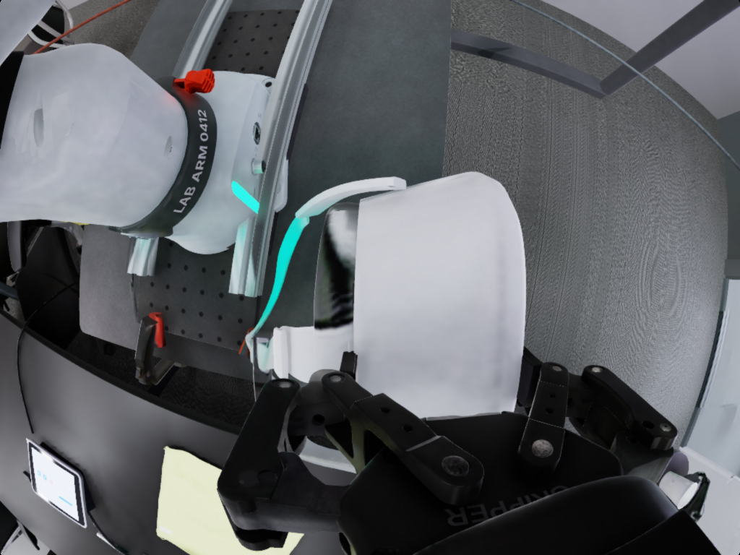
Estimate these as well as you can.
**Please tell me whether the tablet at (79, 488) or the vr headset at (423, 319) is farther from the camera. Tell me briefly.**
The more distant is the tablet.

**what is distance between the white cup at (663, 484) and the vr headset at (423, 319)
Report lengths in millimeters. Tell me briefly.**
Looks like 1040 mm.

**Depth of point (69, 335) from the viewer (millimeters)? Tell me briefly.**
It's 785 mm away.

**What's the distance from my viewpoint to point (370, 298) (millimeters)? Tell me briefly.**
Around 143 mm.

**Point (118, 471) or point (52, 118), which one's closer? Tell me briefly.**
Point (52, 118) is closer.

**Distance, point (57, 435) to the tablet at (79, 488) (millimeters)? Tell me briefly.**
Looks like 156 mm.

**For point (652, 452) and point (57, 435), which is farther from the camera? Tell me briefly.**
Point (57, 435), I'd say.

